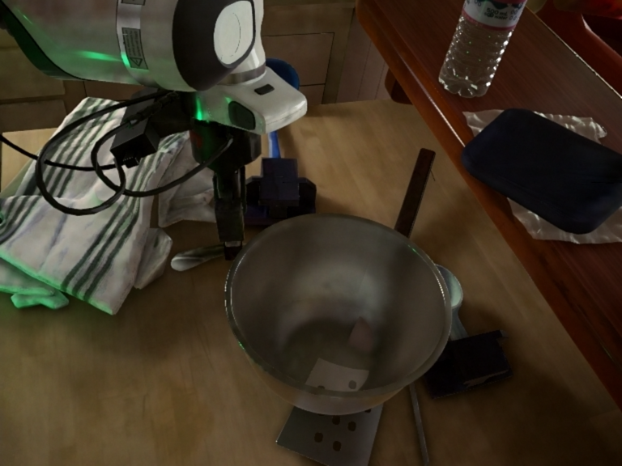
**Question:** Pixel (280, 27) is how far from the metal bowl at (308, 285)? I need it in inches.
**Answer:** 32

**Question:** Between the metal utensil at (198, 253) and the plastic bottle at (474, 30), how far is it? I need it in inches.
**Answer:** 16

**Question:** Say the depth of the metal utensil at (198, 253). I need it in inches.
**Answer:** 27

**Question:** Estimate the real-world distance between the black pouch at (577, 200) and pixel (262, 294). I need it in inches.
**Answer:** 13

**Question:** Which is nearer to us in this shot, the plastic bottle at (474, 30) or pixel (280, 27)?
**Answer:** plastic bottle at (474, 30)

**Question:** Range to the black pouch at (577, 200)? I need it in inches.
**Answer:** 23

